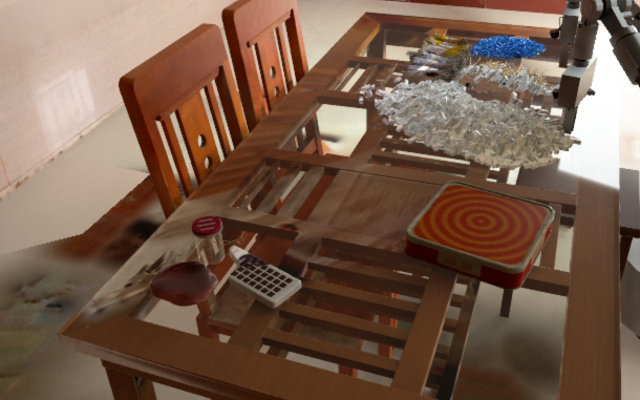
Find the depth of the dark red pouch at column 187, row 287. I'd estimate 1.22 m.
Is the dining chair at column 263, row 13 more in the foreground than pixel column 432, row 201? nope
What's the camera depth reading for pixel column 180, row 45? About 1.56 m from the camera.
Between pixel column 134, row 93 and pixel column 491, row 130, what's closest to the camera? Pixel column 134, row 93 is in front.
How far back from the lens is pixel column 192, row 293? Approximately 1.21 m.
Judge whether pixel column 250, row 280 lies more than 0.5 m away from the camera. yep
How distant is the dark red pouch at column 187, row 287 from the dining chair at column 263, row 13? Looks like 0.98 m.
Straight-line distance, pixel column 491, row 130 to pixel column 134, row 93? approx 0.86 m
